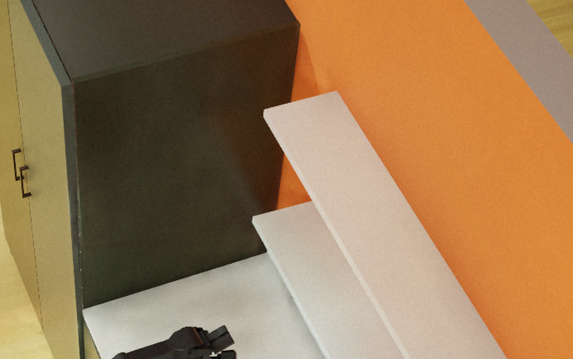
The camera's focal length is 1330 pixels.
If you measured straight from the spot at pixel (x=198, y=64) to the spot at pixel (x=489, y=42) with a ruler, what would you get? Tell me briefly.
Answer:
About 101 cm, straight-line.
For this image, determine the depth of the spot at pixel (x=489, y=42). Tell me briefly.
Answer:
Roughly 255 cm from the viewpoint.
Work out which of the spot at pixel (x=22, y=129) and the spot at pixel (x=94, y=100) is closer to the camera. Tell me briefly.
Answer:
That would be the spot at pixel (x=94, y=100).
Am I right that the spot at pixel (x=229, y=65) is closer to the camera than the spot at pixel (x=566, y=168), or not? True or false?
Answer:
false
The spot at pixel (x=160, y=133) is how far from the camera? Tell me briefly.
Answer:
Close to 349 cm.
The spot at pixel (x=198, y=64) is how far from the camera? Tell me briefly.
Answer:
336 cm.
